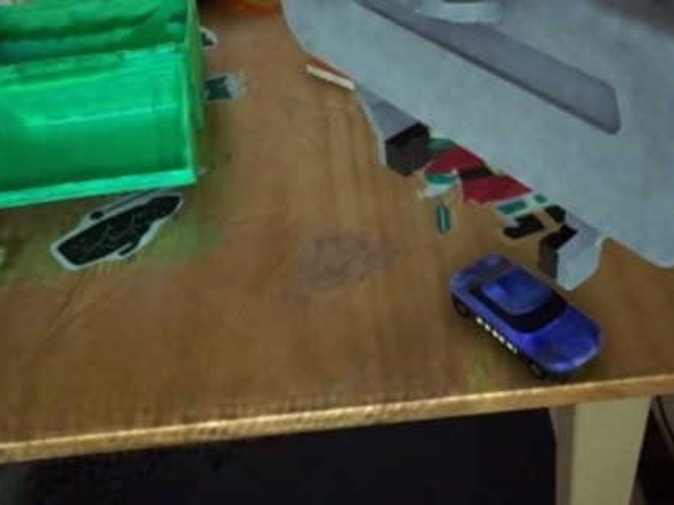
(1) does the camera sit more than 80 centimeters from the point at (x=501, y=366)
Solution: No.
(2) Which is farther from the spot the photo was taken from, the point at (x=499, y=32) or the green container at (x=73, y=74)?
Solution: The green container at (x=73, y=74).
(3) i need the depth for the point at (x=324, y=51)
I need it in cm.
Solution: 34.3 centimeters.
(4) how far between the point at (x=621, y=139) and the green container at (x=73, y=74)
I need it in cm.
Solution: 33.4 centimeters.
(5) What's the as-the-crow-flies distance from the point at (x=499, y=32) to the point at (x=501, y=366), in cm?
Solution: 15.5 centimeters.
(6) Depth of the point at (x=49, y=400) from the viewer, in cm?
Solution: 36.9 centimeters.
(7) in the picture how much farther away the point at (x=119, y=70) is than the point at (x=621, y=139)
I need it in cm.
Solution: 23.6 centimeters.
